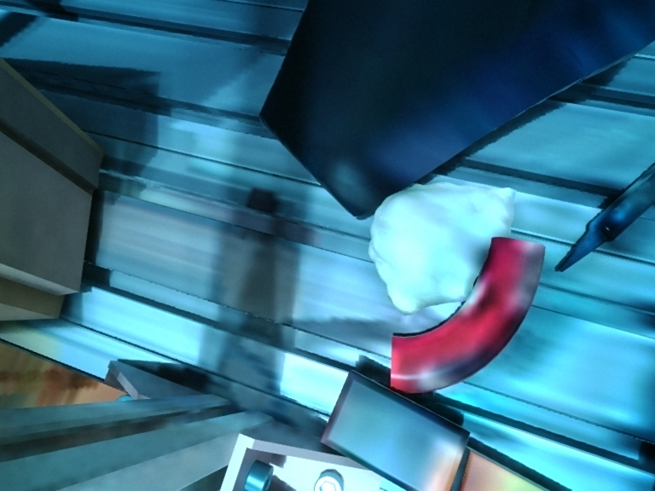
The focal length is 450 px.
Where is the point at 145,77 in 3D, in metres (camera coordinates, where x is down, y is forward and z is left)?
(-0.088, 0.231, 0.095)

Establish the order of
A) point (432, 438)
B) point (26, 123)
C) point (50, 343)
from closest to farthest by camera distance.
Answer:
point (432, 438), point (26, 123), point (50, 343)

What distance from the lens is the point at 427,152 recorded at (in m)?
0.167

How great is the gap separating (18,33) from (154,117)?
113mm

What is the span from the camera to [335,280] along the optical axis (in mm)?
186

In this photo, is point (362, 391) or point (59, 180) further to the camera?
point (59, 180)

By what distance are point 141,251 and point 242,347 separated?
0.218 feet

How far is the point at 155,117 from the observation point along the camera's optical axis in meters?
0.223

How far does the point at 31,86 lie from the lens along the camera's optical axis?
17.4 centimetres

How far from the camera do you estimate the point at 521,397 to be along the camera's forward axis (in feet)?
0.541

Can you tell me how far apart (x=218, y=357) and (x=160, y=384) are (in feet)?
0.083

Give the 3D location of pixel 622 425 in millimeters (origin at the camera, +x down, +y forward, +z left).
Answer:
(62, 158, -102)

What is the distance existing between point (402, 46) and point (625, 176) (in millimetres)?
105

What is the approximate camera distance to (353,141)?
16.7 centimetres

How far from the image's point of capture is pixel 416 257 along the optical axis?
0.537ft

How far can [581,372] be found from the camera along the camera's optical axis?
0.540 feet

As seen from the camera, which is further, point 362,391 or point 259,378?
point 259,378

